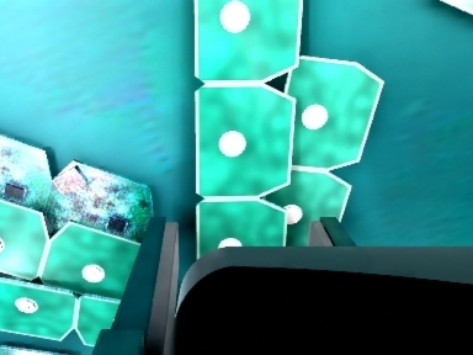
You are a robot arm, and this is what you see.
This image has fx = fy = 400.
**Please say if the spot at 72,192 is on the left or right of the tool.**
left

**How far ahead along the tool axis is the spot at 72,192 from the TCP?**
0.4 inches

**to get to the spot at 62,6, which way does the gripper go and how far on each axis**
1.7 inches left, 2.3 inches up, 0.4 inches forward

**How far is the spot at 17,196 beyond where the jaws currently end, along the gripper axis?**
0.3 inches

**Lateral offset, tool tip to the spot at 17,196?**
2.4 inches left

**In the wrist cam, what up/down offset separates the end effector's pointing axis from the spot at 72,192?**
0.4 inches up

